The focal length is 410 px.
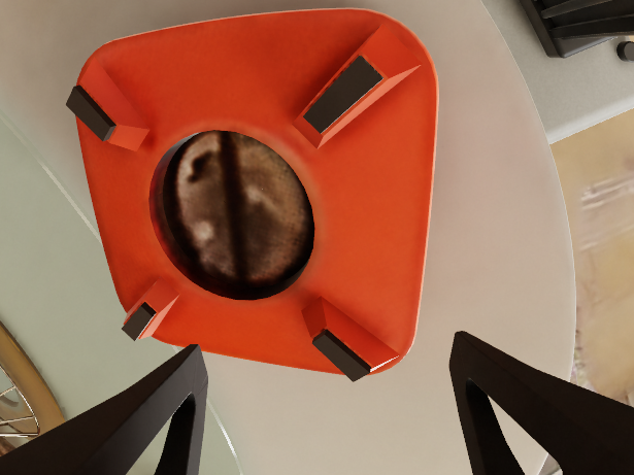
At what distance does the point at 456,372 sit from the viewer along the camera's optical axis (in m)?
0.109

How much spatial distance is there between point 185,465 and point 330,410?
0.250 meters

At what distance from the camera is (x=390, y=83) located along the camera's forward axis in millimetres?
132

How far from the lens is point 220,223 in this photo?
0.629ft

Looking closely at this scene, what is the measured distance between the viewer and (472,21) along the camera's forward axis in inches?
7.01

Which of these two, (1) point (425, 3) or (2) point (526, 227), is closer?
(1) point (425, 3)

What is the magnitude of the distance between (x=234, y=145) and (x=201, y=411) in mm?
113

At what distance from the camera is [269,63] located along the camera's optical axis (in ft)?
0.478

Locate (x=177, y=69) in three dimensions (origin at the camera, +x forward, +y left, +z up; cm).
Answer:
(15.5, 5.8, 7.1)

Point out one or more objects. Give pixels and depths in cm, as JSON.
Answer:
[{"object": "orange stove", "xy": [282, 137], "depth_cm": 15.4}]

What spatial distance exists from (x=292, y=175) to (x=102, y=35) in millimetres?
182

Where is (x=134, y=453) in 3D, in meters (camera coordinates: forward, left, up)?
(0.064, 0.035, -0.040)

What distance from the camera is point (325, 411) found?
321mm

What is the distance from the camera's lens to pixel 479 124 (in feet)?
0.656

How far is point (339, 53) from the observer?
0.139 meters

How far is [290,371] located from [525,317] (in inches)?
7.13

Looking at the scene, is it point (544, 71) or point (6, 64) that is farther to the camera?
point (544, 71)

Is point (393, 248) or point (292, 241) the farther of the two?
point (292, 241)
